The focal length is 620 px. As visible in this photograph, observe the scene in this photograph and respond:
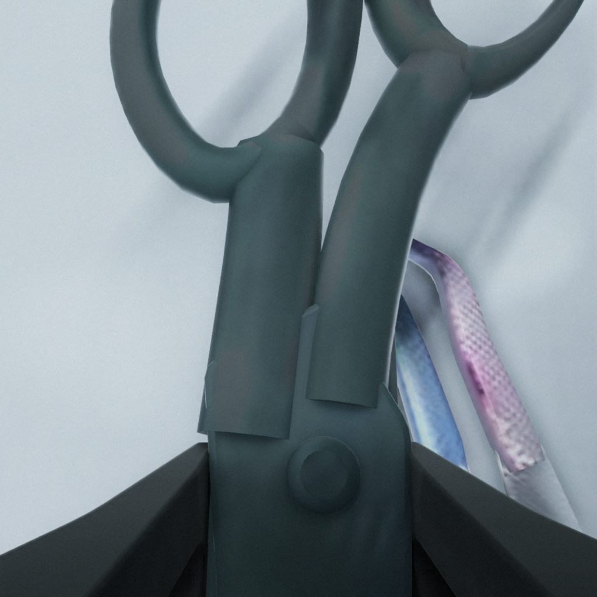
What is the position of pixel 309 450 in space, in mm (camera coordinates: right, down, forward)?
(1, 20, 80)

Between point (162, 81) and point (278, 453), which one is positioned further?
point (162, 81)

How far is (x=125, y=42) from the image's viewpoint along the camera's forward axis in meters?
0.10

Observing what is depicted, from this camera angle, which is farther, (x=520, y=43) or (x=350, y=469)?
(x=520, y=43)

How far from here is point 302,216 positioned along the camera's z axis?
94 millimetres

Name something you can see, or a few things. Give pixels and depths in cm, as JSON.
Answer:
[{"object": "large dark grey scissors", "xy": [295, 433], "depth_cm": 8.4}]

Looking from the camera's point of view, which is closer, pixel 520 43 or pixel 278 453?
pixel 278 453

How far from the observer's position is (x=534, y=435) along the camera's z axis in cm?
12.6

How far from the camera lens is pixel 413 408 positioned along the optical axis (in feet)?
0.42

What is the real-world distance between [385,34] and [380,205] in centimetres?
3.6

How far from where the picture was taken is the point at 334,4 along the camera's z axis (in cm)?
10.5

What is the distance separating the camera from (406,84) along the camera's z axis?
0.332 feet

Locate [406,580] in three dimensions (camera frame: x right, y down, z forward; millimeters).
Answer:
(14, 36, 78)

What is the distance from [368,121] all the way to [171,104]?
33 millimetres

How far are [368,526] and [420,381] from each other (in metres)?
0.05

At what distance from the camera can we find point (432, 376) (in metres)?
0.13

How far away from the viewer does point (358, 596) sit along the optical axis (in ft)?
0.25
